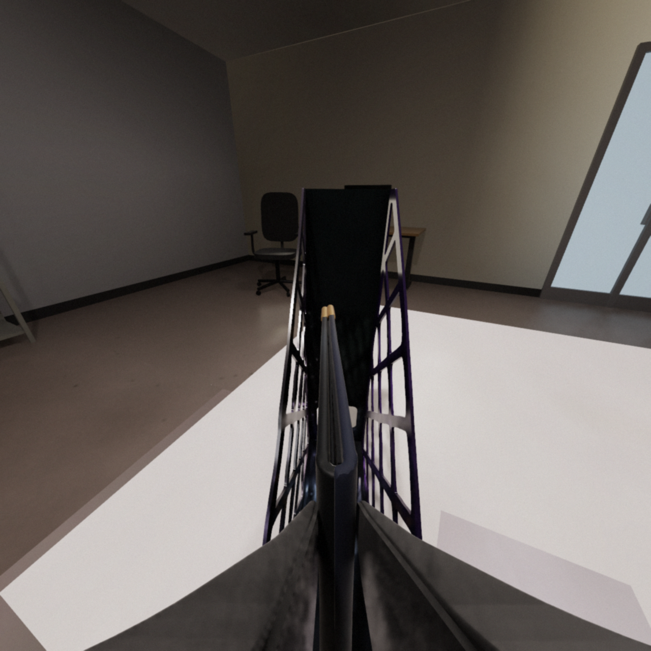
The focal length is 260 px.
between the black notebook @ [333, 402] and the dark magazine file holder @ [352, 254] which is further from camera
[1] the dark magazine file holder
[2] the black notebook
-> 1
What's the camera depth reading for the surface at [640, 471]?
[1] 63.5 cm
[2] 31.4 cm
-> 2
distance from camera to the surface at [109, 435]?
[1] 510.6 cm
[2] 320.6 cm
[3] 126.4 cm
[4] 201.3 cm
-> 3
If I'm looking through this camera, how far away is the surface at [87, 539]?
[1] 24.6 cm
[2] 50.3 cm
[3] 102.8 cm
[4] 12.0 cm
-> 1
